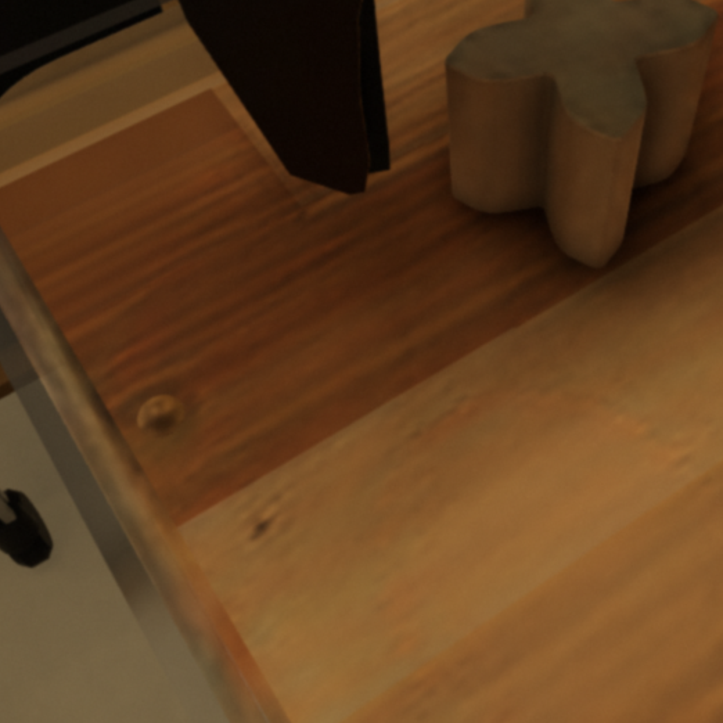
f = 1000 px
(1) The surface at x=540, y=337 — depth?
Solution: 12.3 cm
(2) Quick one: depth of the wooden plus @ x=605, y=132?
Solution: 10.7 cm
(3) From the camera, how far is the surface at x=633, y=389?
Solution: 11.8 cm
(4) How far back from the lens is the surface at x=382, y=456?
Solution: 11.8 cm
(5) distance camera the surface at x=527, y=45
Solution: 11.5 cm
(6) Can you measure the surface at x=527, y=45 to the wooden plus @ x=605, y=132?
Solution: 1.6 cm
